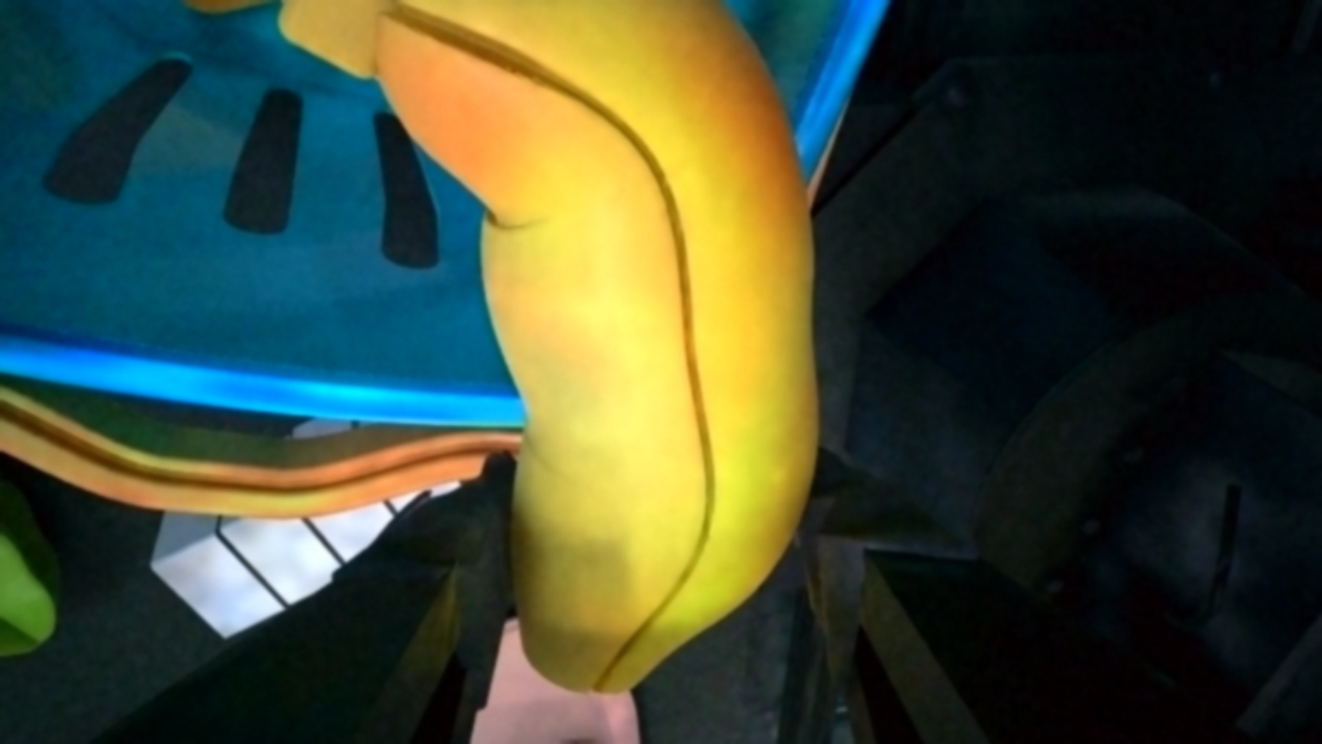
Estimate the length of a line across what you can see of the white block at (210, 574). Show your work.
True size ~ 4.5 cm
Edges: (165, 513), (249, 626)
Apparent size = sqrt((249 - 165)**2 + (626 - 513)**2) = 141 px
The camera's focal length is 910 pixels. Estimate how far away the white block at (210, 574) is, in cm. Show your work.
Distance from the camera = focal length * true size / apparent size = 910 * 4.5 / 141 = 29.0 cm
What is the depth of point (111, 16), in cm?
22.5
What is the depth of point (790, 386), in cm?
9.5
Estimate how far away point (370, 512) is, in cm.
28.4
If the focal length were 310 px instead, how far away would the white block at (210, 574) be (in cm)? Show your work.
Distance from the camera = focal length * true size / apparent size = 310 * 4.5 / 141 = 9.9 cm
